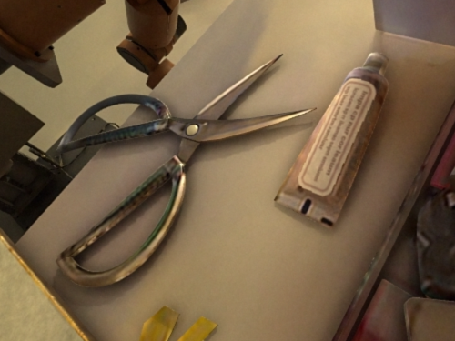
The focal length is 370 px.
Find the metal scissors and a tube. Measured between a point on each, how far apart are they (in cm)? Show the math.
Metal scissors: at (208, 132), depth ~ 25.3 cm
Tube: at (317, 184), depth ~ 20.9 cm
Offset in the image plane ~ 7.6 cm
Depth offset = 25.3 - 20.9 = 4.4 cm
Total distance = sqrt(offset in the image plane**2 + depth offset**2) = sqrt(7.6**2 + 4.4**2) = 8.8 cm
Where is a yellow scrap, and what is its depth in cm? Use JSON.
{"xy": [151, 333], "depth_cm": 19.4}
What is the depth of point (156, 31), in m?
0.77
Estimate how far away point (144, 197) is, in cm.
24.0
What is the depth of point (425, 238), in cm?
17.3
